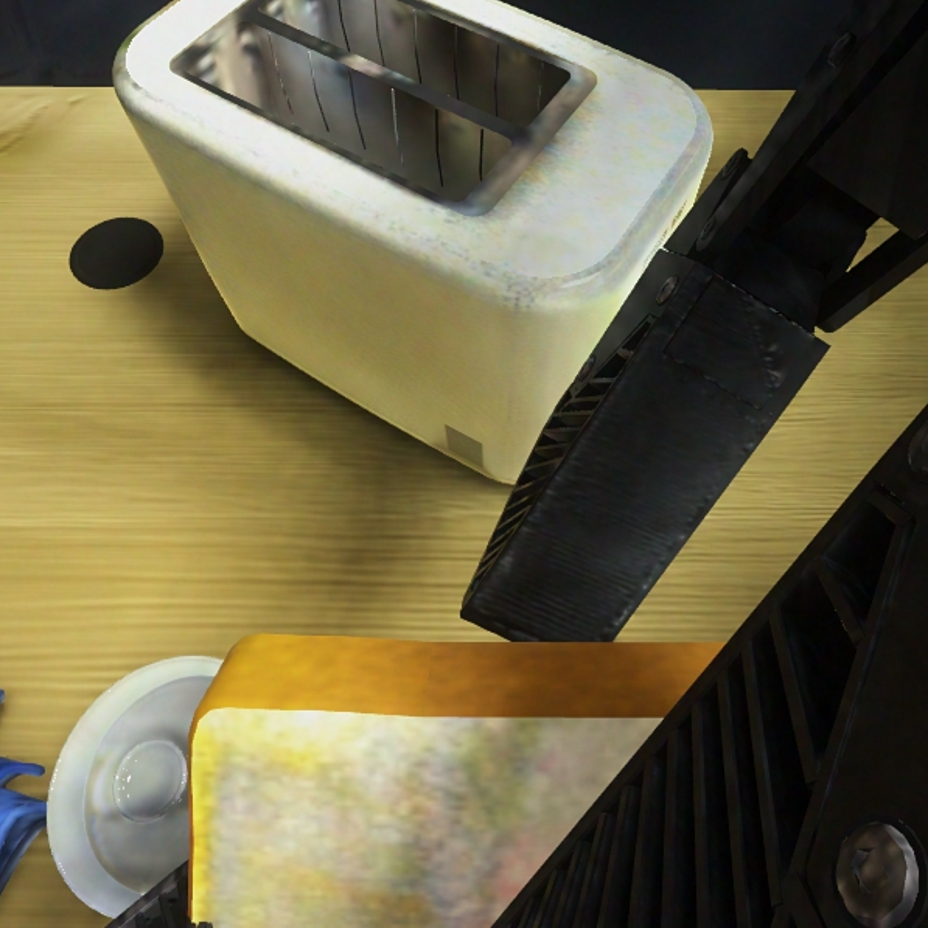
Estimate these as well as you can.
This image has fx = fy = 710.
Question: Sideways adjustment for the cream toaster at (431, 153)?
A. 2.6 cm to the right
B. 2.6 cm to the left
Answer: B

Question: In camera terms, does the TCP go up or down to point at the cream toaster?
A. down
B. up
Answer: B

Question: What is the depth gap between the gripper fingertips and the cream toaster, along the approach direction only?
A. 20.6 cm
B. 13.8 cm
C. 30.8 cm
Answer: A

